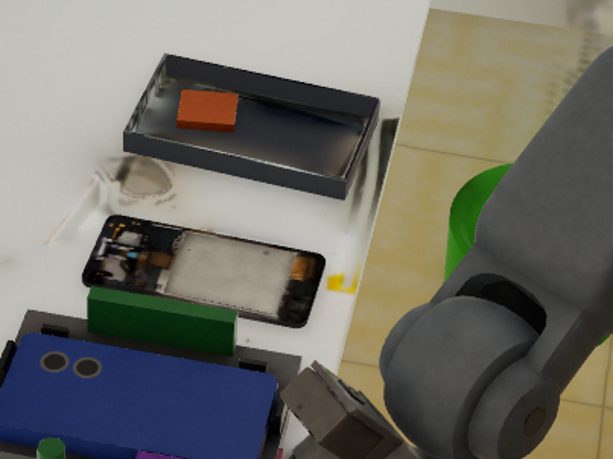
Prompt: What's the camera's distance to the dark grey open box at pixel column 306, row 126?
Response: Depth: 1.60 m.

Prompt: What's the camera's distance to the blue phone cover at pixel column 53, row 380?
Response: Depth: 1.34 m.

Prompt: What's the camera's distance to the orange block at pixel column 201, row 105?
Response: Depth: 1.60 m.

